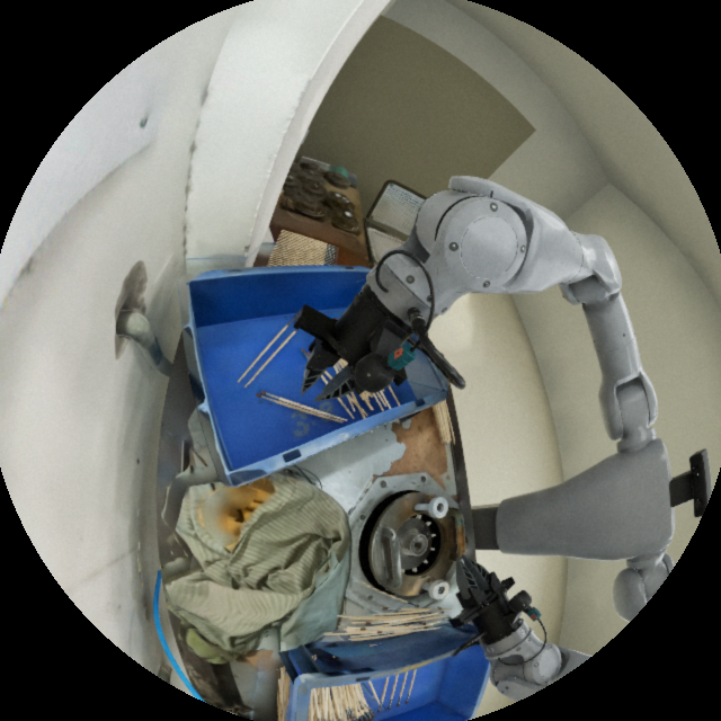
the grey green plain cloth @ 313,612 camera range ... 26.1 cm
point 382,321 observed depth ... 22.2 cm
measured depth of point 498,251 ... 16.6 cm
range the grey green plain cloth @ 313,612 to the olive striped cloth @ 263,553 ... 13.6 cm
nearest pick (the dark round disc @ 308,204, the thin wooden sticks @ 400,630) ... the thin wooden sticks
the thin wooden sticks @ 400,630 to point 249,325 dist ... 68.5 cm
